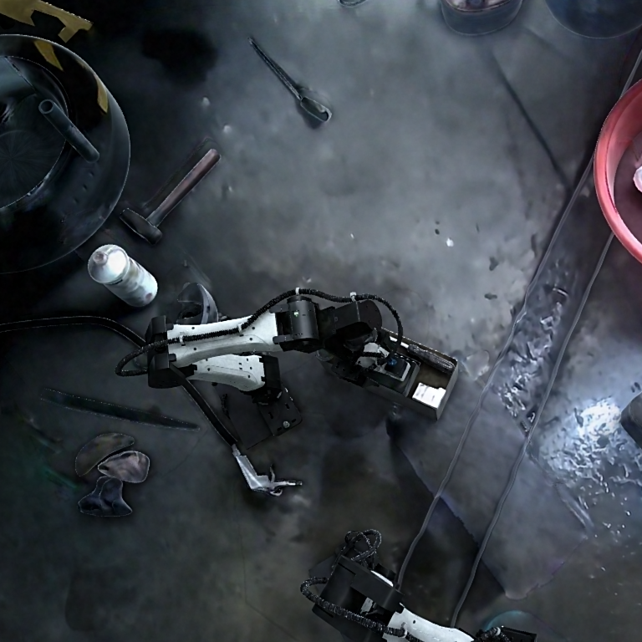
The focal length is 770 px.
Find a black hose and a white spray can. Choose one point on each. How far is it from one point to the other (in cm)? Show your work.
Black hose: at (118, 328), depth: about 172.9 cm
White spray can: at (118, 267), depth: about 158.6 cm
Difference across the image: about 13.6 cm
Depth difference = 172.9 - 158.6 = 14.3 cm
Straight-line distance = sqrt(difference across the image^2 + depth difference^2) = sqrt(13.6^2 + 14.3^2) = 19.7 cm
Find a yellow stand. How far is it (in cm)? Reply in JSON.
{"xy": [21, 12], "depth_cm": 188.5}
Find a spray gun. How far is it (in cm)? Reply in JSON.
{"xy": [266, 486], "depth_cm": 159.8}
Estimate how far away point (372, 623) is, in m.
1.080
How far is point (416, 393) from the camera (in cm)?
149.3
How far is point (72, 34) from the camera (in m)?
1.981
